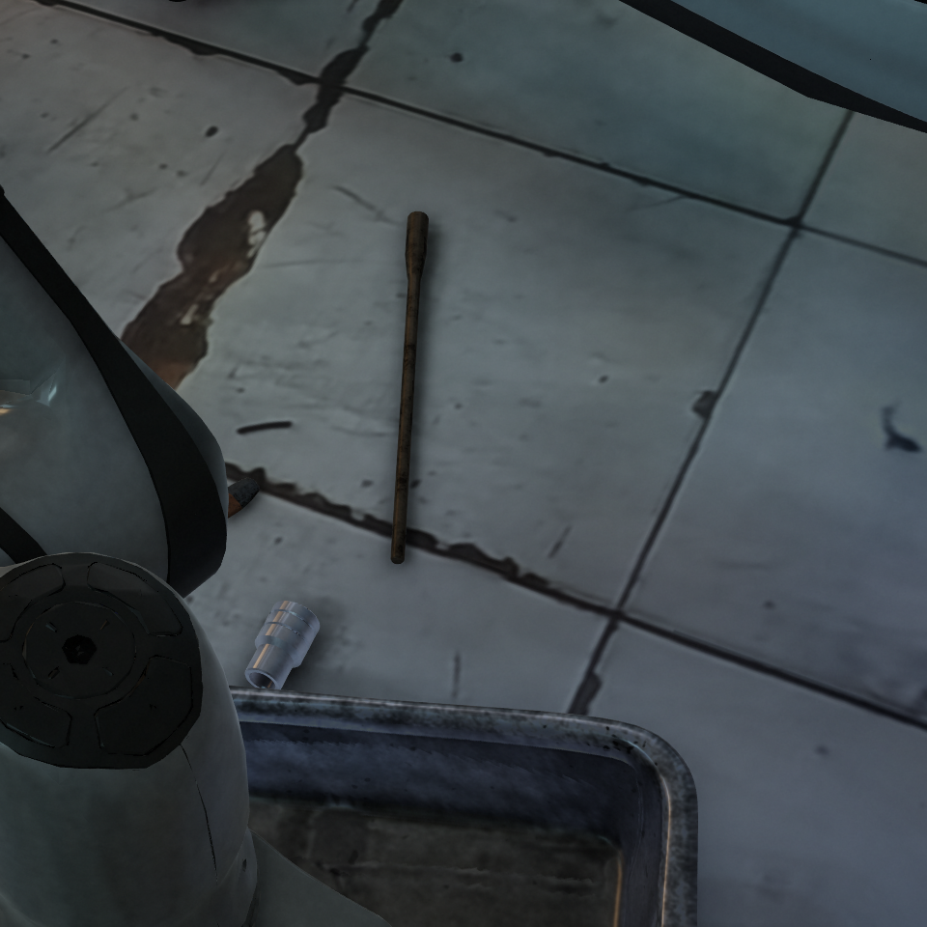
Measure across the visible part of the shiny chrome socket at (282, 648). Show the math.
True size: about 2.6 cm
Edges: (257, 634), (303, 659)
Apparent size = sqrt((303 - 257)^2 + (659 - 634)^2) = 52 px
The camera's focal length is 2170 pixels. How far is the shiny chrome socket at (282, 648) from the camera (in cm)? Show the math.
Depth = focal length * true size / apparent size = 2170 * 2.6 / 52 = 108.5 cm
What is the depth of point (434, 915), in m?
1.013
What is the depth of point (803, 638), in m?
1.107
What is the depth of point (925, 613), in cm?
111.5
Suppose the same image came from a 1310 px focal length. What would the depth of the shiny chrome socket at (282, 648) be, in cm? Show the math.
Depth = focal length * true size / apparent size = 1310 * 2.6 / 52 = 65.5 cm
